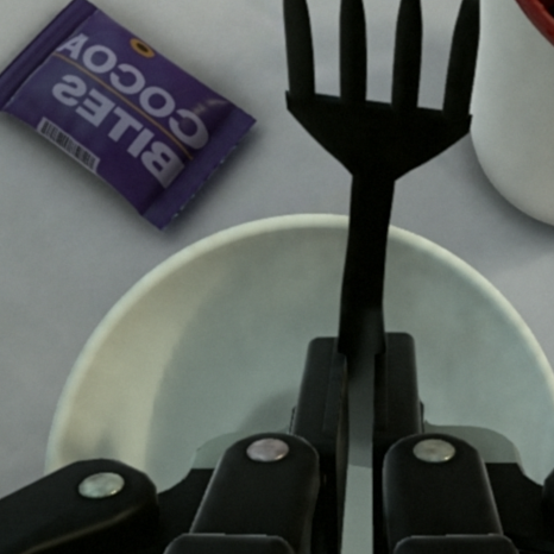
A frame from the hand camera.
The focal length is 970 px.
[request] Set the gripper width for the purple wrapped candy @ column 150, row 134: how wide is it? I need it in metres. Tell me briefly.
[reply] The physical width of the purple wrapped candy @ column 150, row 134 comes out to 0.040 meters.
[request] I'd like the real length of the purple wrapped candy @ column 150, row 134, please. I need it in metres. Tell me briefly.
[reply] At full length, the purple wrapped candy @ column 150, row 134 measures close to 0.070 meters.
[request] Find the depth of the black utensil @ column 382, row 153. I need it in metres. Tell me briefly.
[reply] The z-distance from the camera to the black utensil @ column 382, row 153 is 0.120 meters.
